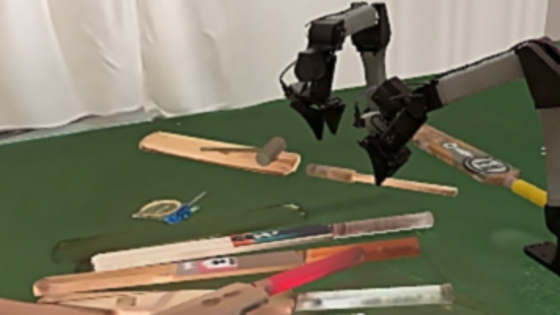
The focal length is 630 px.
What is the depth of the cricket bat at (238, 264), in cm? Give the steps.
Physical size ~ 84.5 cm
Endpoints: (33, 287), (419, 245)
Size in pixels = sqrt((419 - 33)**2 + (287 - 245)**2) = 388 px
Distance from the camera = focal length * physical size / size in pixels = 630 * 84.5 / 388 = 137.2 cm
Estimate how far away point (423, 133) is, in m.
2.011
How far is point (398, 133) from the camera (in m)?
1.422
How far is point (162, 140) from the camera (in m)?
2.202
